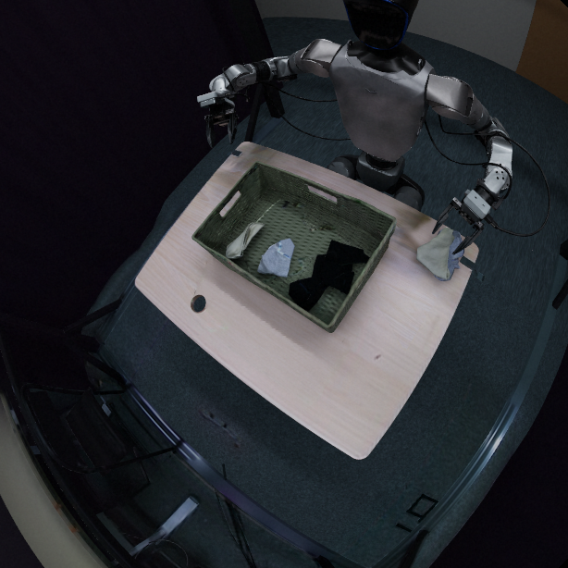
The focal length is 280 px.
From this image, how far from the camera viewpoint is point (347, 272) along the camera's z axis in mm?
614

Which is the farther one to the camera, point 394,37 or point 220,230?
point 220,230

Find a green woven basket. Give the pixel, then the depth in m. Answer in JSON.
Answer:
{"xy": [314, 223], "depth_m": 0.689}

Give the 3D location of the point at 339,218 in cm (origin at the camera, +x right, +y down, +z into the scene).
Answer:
(14.2, -16.5, 67.6)

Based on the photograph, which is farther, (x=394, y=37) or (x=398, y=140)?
(x=398, y=140)

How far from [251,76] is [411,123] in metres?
0.407

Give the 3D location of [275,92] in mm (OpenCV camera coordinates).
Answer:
(-54, -1352, 1618)

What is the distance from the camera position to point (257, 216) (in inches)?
28.87

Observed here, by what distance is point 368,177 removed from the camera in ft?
2.436

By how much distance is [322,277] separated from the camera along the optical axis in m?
0.631

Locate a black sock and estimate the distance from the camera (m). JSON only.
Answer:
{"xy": [338, 254], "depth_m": 0.631}

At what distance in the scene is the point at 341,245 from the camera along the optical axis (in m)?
0.643

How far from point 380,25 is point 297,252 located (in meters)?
0.529

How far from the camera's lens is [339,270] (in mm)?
612

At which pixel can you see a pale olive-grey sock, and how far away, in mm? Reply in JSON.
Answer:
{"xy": [430, 250], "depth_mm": 593}

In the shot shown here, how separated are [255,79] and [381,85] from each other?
348mm

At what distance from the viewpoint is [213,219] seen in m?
0.645

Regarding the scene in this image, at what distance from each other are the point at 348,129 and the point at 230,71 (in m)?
0.332

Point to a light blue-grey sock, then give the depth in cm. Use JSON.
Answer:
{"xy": [276, 253], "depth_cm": 66.7}

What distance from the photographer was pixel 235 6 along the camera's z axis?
96.1 centimetres
